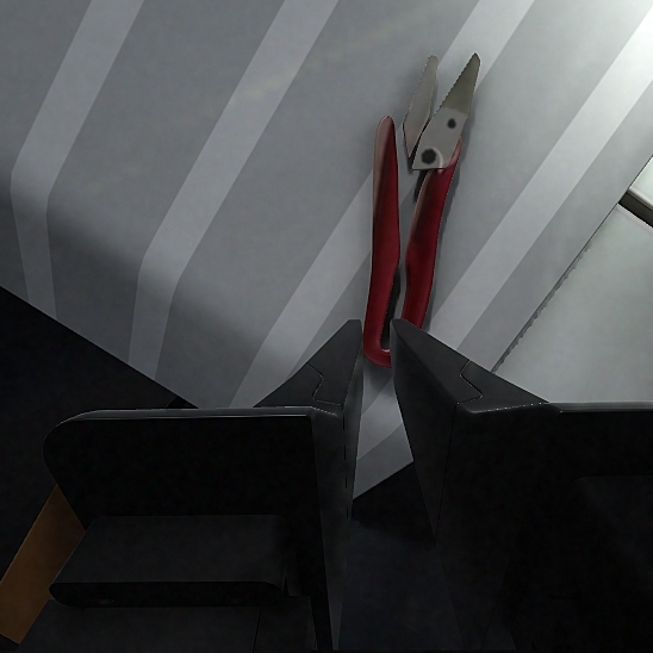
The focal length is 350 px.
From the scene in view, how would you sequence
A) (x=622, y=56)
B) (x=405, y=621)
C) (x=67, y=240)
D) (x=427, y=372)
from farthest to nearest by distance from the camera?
(x=405, y=621) → (x=67, y=240) → (x=622, y=56) → (x=427, y=372)

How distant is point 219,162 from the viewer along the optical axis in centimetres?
14.3

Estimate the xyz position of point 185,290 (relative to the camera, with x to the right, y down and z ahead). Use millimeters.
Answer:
(-60, -16, 154)

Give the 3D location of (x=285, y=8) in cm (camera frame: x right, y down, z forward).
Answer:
(-1.5, -11.9, 13.2)

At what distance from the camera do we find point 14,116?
0.476ft

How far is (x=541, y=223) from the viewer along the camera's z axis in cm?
13.8

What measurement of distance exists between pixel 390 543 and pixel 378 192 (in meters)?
0.21

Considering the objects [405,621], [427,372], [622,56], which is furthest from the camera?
[405,621]

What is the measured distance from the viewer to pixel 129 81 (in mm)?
140

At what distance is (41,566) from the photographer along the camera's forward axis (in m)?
0.52

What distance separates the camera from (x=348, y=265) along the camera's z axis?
0.15 m

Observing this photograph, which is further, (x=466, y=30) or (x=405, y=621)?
(x=405, y=621)

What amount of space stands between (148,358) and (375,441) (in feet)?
0.41

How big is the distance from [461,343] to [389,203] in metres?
0.07

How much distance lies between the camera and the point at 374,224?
5.31 inches

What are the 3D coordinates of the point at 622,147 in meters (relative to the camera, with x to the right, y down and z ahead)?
(0.115, -0.069, 0.131)

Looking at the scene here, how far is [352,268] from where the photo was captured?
5.74 inches

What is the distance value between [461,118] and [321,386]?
0.389 feet

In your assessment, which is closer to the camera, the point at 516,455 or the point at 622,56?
the point at 516,455

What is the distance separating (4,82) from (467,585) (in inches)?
8.72

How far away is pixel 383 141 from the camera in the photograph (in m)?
0.13

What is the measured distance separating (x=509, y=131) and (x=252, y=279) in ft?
0.39
